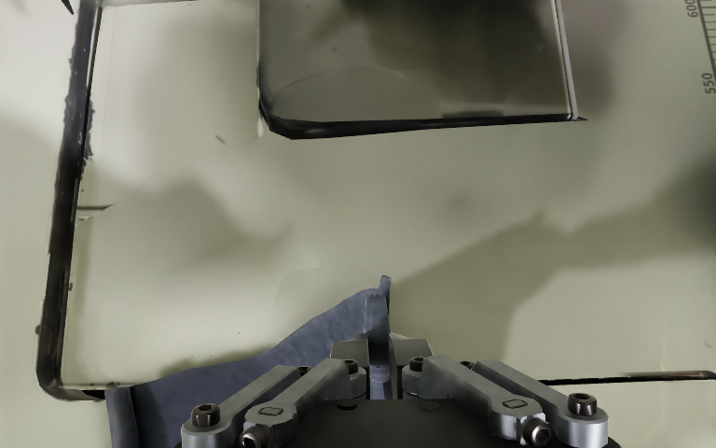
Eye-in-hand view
Pixel (576, 218) lies at roughly 30.0 cm from the camera.
Weighing pixel (318, 218) against pixel (512, 439) for camera distance, the nearer is pixel (512, 439).
The image puts pixel (515, 135) at a depth of 31.5 cm.
The image puts pixel (125, 225) at a depth of 31.0 cm.
Seen from the camera, pixel (664, 148) lies at a depth of 30.9 cm.
